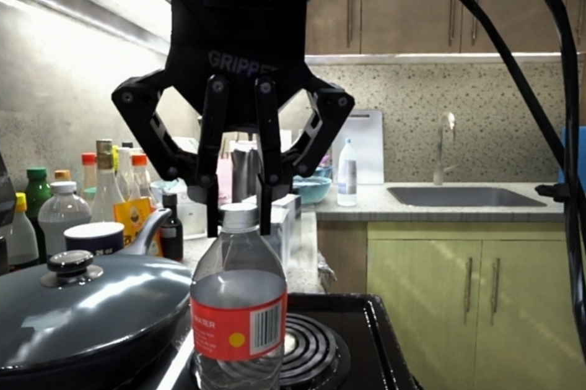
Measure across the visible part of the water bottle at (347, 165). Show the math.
Physical size: about 24.9 cm
Opposite edges: (347, 138), (347, 206)
Size in the image = 206 - 138 = 68 px
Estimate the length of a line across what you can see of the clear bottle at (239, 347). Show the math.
Physical size: about 6.0 cm
Opposite edges: (194, 347), (284, 347)
Size in the image = 284 - 194 = 90 px
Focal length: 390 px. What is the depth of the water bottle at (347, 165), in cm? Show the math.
Distance = focal length * physical size / size in the image = 390 * 24.9 / 68 = 142.8 cm
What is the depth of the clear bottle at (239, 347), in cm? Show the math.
Distance = focal length * physical size / size in the image = 390 * 6.0 / 90 = 26.0 cm
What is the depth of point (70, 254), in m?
0.45
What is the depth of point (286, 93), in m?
0.23
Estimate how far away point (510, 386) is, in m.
1.48
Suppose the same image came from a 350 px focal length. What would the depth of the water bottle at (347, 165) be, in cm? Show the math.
Distance = focal length * physical size / size in the image = 350 * 24.9 / 68 = 128.2 cm
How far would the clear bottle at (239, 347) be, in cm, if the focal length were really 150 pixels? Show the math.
Distance = focal length * physical size / size in the image = 150 * 6.0 / 90 = 10.0 cm
